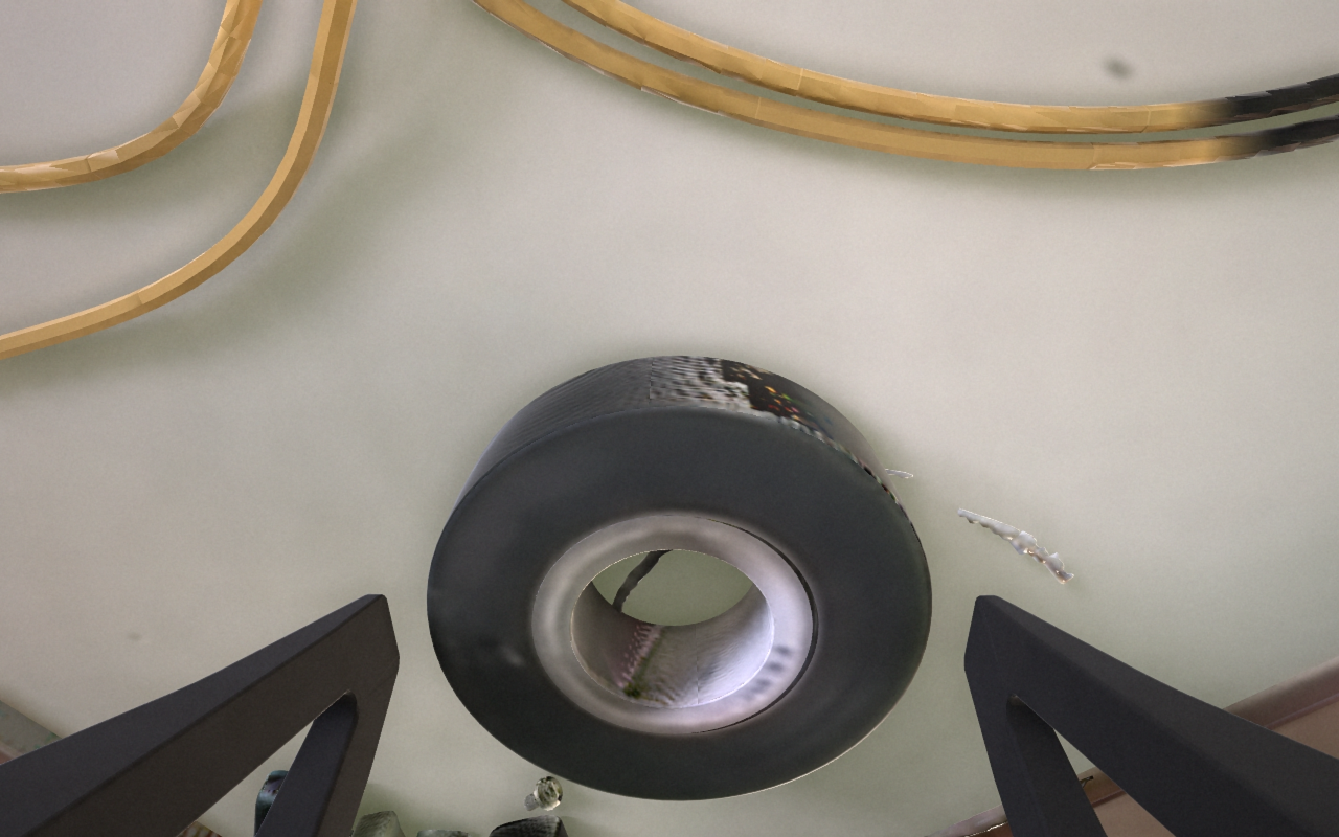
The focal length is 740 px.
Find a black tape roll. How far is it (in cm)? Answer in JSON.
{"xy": [796, 465], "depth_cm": 10.0}
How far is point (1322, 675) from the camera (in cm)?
13.8
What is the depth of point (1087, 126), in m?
0.10
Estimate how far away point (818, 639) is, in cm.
11.3
